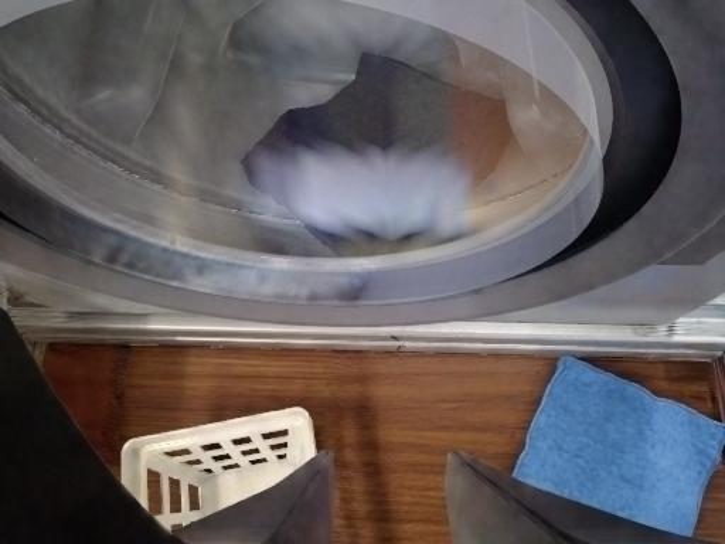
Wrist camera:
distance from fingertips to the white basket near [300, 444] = 8 in
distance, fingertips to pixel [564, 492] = 10 in
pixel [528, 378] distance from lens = 14 in
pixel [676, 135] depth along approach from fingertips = 2 in
